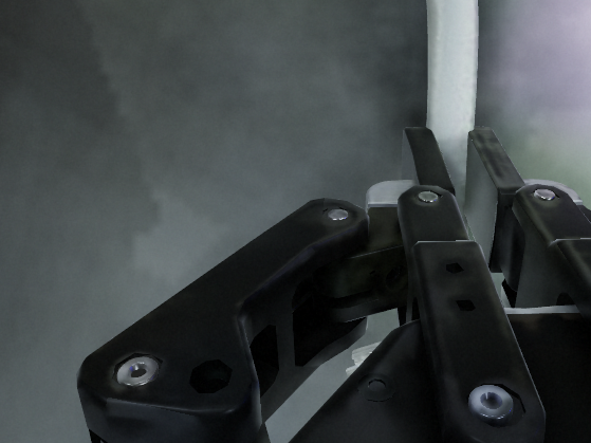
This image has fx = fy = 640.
the spot at <16, 31> range from camera (m)	0.203
the spot at <522, 97> range from camera (m)	0.182
the spot at <21, 437> range from camera (m)	0.257
